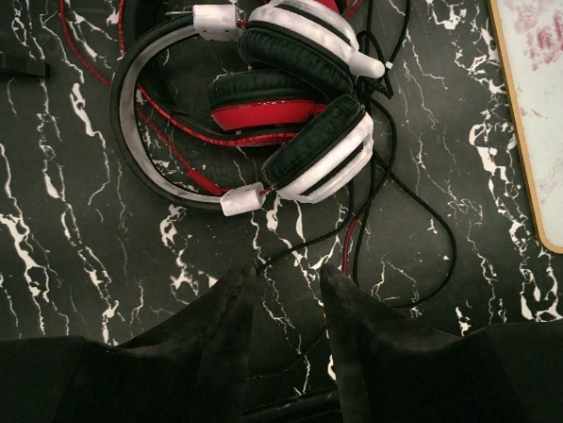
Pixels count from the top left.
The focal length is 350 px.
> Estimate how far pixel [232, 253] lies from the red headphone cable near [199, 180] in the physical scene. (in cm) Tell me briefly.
Straight-line distance, the red headphone cable near [199, 180] to pixel [232, 253]: 7.9 centimeters.
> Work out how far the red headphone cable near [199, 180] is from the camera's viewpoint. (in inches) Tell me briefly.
The camera is separated from the red headphone cable near [199, 180] by 13.4 inches.
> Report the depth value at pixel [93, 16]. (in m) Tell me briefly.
Pixel [93, 16] appears at a camera distance of 0.333 meters.
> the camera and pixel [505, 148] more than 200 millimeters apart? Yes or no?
Yes
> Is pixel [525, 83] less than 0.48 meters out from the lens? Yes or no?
Yes
